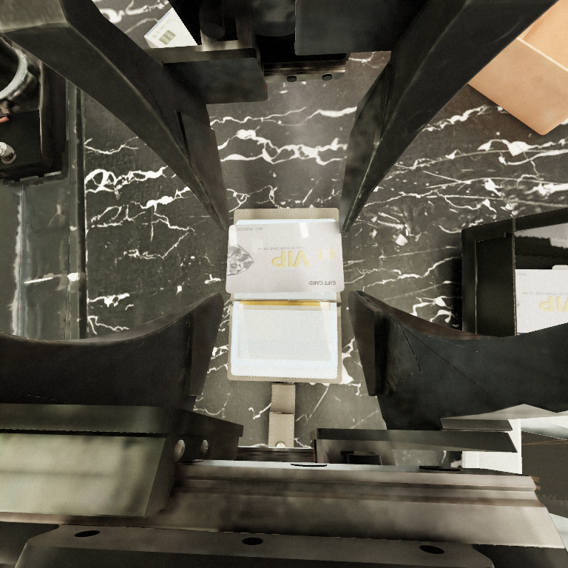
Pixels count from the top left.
How much farther from the camera is the gold card seen at x=281, y=303 than the silver card seen at x=289, y=263? (Unit: cm) Round it. Say it as you would aloud.
Four centimetres

From the camera, how far is the grey card holder seen at x=256, y=355? (Unit: cm) Round it. Say it as you would aloud.
Nineteen centimetres

Tell me if point x=281, y=200 is nearer to the camera than 10 centimetres. Yes or no?
No

Depth-wise, which is further back, point x=475, y=193 or point x=413, y=490?
Point x=475, y=193

Please determine how far apart the silver card seen at x=289, y=263 and the gold card seen at x=281, y=303 are. (Unit: cm) Round it. Say it as you would aloud.
Five centimetres

